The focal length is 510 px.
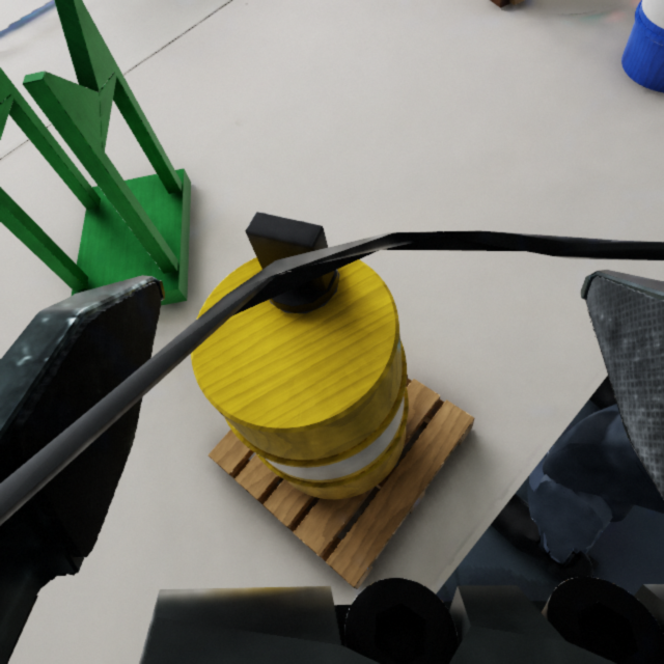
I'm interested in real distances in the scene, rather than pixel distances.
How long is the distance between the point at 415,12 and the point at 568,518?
560mm

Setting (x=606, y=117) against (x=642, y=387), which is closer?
(x=642, y=387)

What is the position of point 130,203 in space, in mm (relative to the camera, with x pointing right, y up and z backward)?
(-92, 58, -231)

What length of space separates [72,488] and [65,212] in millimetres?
314

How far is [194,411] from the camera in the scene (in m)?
0.248

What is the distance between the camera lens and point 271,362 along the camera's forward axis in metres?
0.139

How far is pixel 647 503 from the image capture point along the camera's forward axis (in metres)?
0.443

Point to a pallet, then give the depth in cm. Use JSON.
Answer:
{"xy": [393, 512], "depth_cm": 19.9}

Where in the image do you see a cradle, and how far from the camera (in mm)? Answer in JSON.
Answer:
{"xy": [132, 234], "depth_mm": 295}

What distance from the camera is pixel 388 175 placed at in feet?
0.999

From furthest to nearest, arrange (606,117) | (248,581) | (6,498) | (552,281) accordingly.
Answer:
(606,117) > (552,281) > (248,581) > (6,498)

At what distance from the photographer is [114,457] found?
0.080 meters

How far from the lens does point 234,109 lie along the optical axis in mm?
357

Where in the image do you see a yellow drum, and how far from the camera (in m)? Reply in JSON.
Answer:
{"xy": [291, 375], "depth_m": 0.136}

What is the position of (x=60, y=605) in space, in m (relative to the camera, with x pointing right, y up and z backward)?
(-0.114, -0.115, -0.214)

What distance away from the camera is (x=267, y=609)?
0.082 feet

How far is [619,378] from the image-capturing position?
91 mm

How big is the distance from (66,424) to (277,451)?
8.7 cm

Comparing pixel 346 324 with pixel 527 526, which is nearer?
pixel 346 324

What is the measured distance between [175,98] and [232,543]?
314 millimetres
